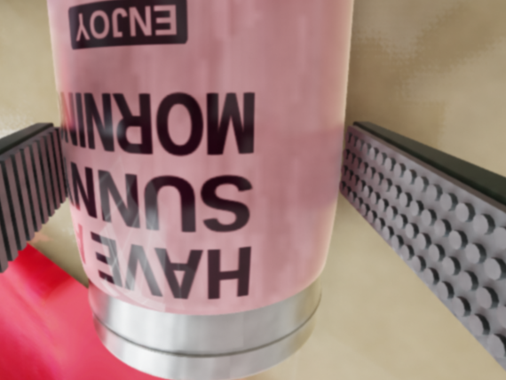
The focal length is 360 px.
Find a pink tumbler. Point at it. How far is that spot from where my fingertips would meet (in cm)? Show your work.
Where the fingertips would meet: pixel (204, 148), depth: about 12.2 cm
Pink tumbler: pixel (186, 116), depth: about 7.1 cm
Ahead = object depth - fingertip depth = 7.1 - 12.2 = -5.1 cm
Right of the fingertips: about -0.3 cm
Down from the fingertips: about -0.4 cm
Distance = sqrt(ahead^2 + right^2 + down^2) = sqrt((-5.1)^2 + (-0.3)^2 + (-0.4)^2) = 5.1 cm
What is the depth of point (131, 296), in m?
0.087
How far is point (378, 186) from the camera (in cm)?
8.8
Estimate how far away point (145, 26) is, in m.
0.068
